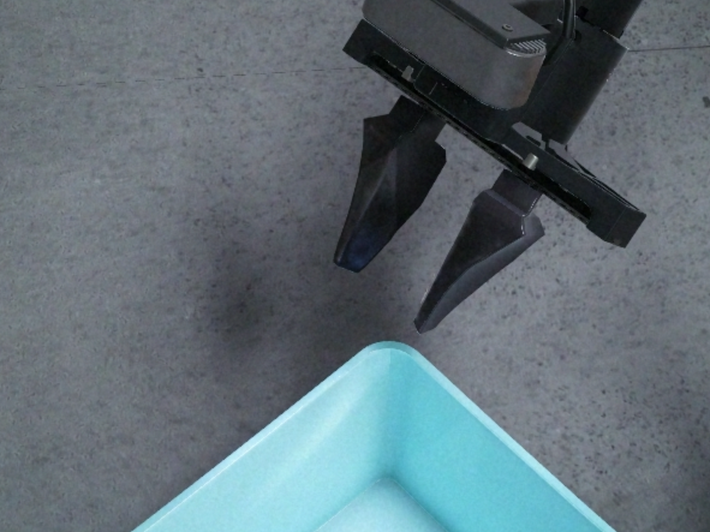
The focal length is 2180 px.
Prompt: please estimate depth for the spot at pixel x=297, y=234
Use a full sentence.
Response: From where the picture was taken, the spot at pixel x=297, y=234 is about 114.0 centimetres away.

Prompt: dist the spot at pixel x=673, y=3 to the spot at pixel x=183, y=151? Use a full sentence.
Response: The spot at pixel x=183, y=151 lies at a distance from the spot at pixel x=673, y=3 of about 29.6 centimetres.

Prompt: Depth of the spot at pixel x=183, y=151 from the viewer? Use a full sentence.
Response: The spot at pixel x=183, y=151 appears at a camera distance of 117.1 centimetres.

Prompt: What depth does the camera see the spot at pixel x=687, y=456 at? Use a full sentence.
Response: In this image, the depth of the spot at pixel x=687, y=456 is roughly 106.7 centimetres.

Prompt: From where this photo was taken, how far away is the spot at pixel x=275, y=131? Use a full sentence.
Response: The depth at the spot at pixel x=275, y=131 is 118.0 centimetres.

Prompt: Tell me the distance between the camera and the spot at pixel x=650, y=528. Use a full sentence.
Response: The camera is separated from the spot at pixel x=650, y=528 by 104.3 centimetres.

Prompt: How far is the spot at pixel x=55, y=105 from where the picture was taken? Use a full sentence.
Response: From the viewpoint of this photo, the spot at pixel x=55, y=105 is 118.7 centimetres away.

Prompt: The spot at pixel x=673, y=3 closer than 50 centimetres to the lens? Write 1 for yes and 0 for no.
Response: 0

